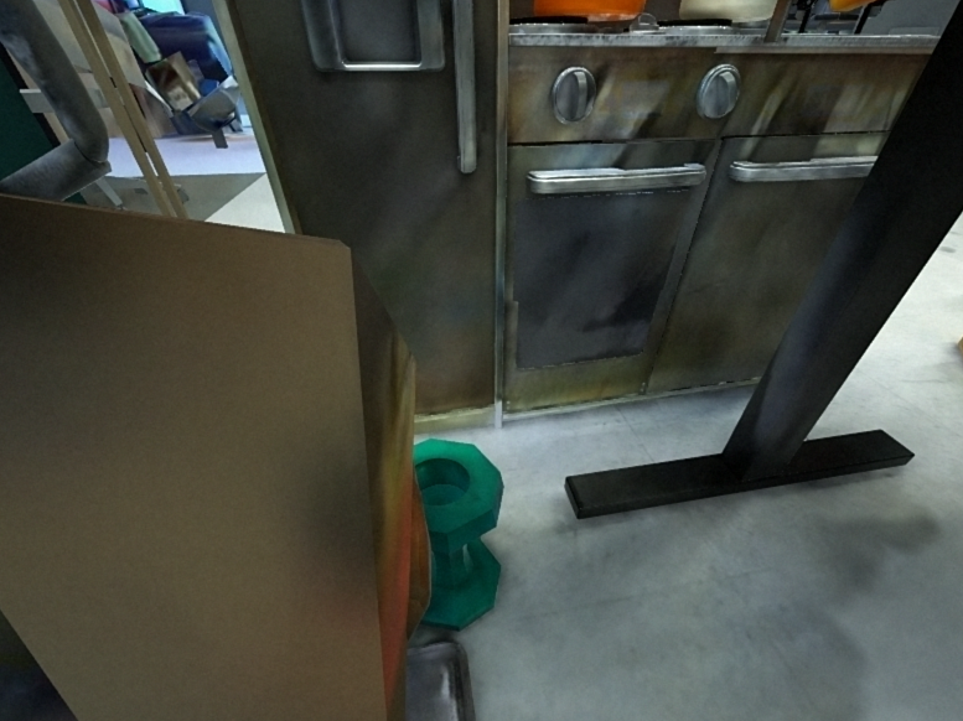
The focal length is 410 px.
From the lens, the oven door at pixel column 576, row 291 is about 656 millimeters away.
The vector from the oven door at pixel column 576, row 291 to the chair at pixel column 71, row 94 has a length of 616 millimeters.
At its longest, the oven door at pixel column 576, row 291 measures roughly 426 millimeters.
